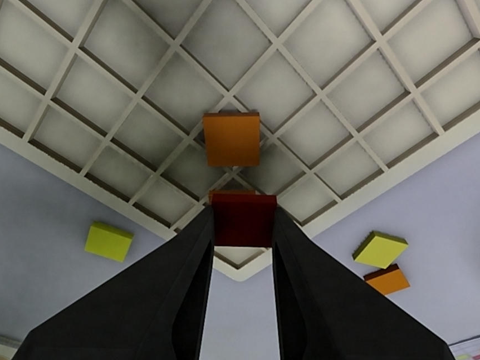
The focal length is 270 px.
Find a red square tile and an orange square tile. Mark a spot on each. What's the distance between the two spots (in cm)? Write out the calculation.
Red square tile: at (232, 213), depth ≈ 11.0 cm
Orange square tile: at (226, 131), depth ≈ 12.6 cm
Gap in the image plane ≈ 3.7 cm
Depth gap = 12.6 - 11.0 = 1.6 cm
Distance = √(gap in the image plane² + depth gap²) = √(3.7² + 1.6²) = 4.0 cm
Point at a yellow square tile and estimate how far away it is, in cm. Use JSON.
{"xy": [380, 243], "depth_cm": 17.8}
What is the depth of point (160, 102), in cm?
12.8
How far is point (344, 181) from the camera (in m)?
0.15
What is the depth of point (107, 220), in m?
0.18
